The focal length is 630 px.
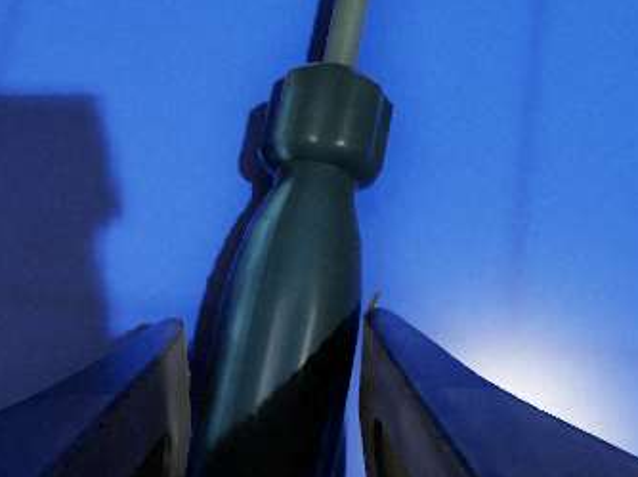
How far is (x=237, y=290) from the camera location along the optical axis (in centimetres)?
9.8

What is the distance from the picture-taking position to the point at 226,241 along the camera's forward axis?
0.390ft

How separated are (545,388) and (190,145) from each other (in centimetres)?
8.1

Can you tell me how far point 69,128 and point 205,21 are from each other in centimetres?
3.4

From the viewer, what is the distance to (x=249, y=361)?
3.59 inches

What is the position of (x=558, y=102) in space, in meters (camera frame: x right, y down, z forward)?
(0.048, -0.027, 0.131)

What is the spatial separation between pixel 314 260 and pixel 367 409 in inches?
0.94

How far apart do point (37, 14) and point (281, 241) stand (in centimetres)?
7.4

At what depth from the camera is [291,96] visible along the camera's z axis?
0.349 ft

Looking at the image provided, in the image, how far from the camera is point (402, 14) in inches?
5.27

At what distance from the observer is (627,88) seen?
0.436 feet

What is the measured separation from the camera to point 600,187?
0.127 m

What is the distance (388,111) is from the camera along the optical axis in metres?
0.112

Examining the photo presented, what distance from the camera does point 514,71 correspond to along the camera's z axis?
13.2 centimetres

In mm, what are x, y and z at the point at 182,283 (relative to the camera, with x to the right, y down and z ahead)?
(-26, 9, 116)

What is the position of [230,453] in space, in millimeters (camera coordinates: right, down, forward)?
(-13, 31, 87)

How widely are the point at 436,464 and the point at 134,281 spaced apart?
0.079 meters
